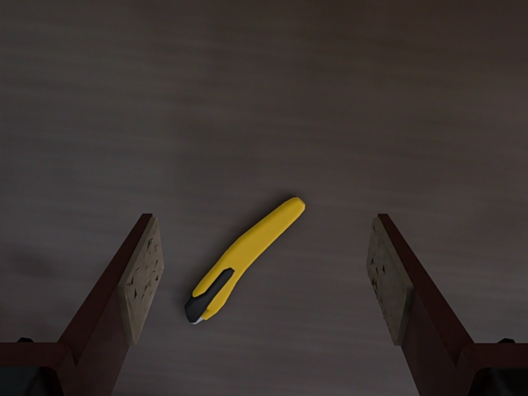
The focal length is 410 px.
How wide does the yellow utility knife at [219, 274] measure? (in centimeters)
Roughly 1.6 centimeters.
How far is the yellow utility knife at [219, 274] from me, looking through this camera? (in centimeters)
It's 24.1 centimeters away.
